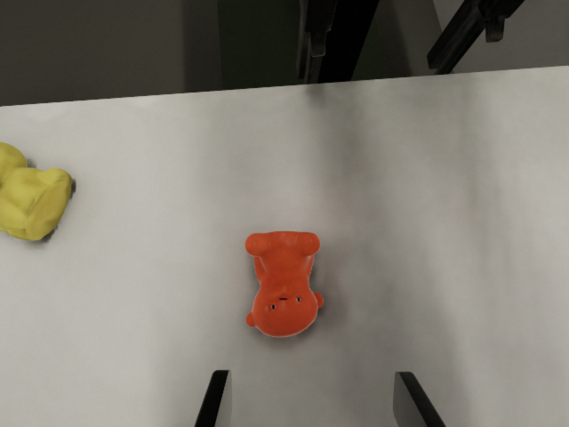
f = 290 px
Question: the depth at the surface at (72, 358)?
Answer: Its depth is about 237 mm.

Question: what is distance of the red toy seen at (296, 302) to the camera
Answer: Looks like 218 mm.

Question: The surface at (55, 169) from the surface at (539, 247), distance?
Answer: The distance is about 441 mm.

